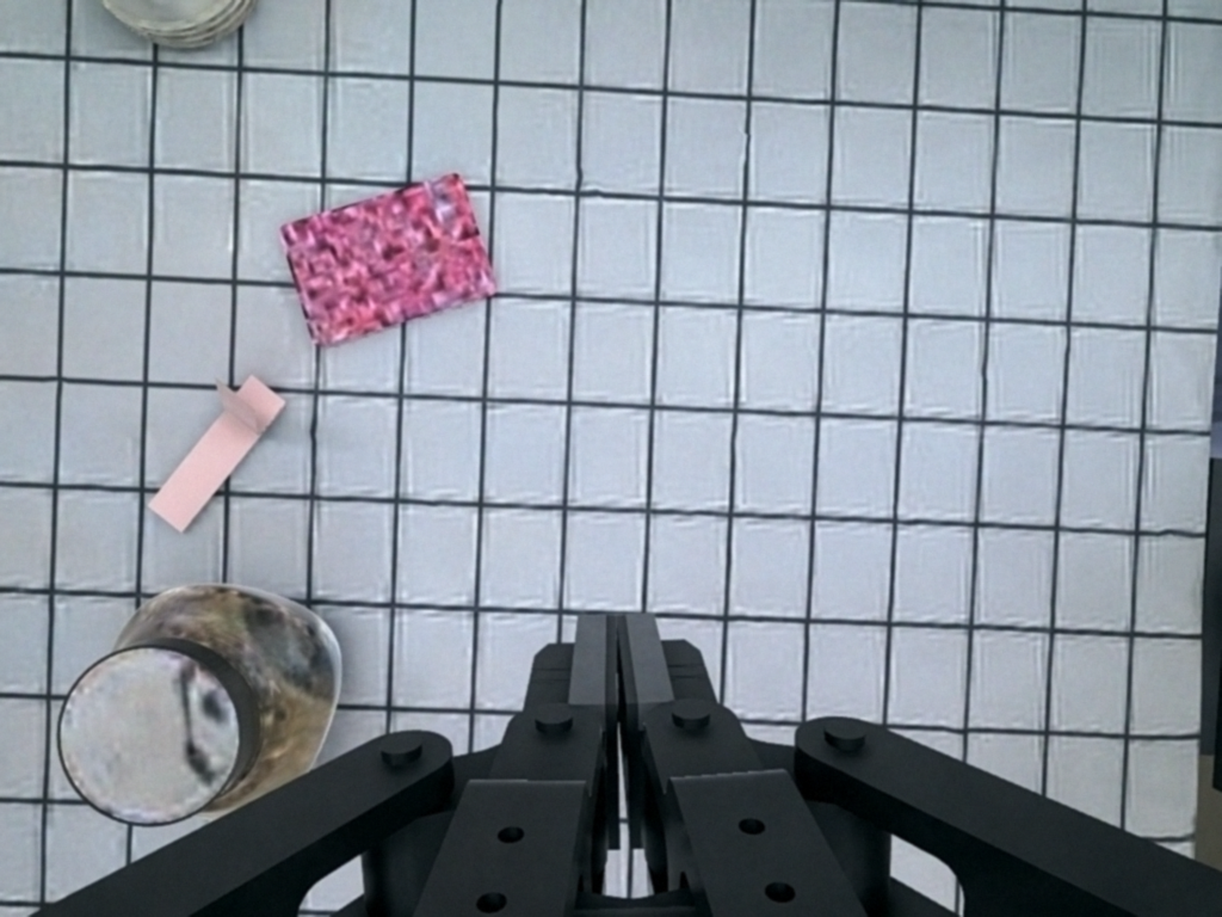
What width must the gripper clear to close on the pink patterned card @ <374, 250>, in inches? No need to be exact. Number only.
2
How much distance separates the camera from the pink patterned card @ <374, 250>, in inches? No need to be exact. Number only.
15
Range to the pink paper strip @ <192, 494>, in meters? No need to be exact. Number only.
0.38
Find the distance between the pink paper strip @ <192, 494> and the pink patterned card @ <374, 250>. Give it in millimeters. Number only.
135
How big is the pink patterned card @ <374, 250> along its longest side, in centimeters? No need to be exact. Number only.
9
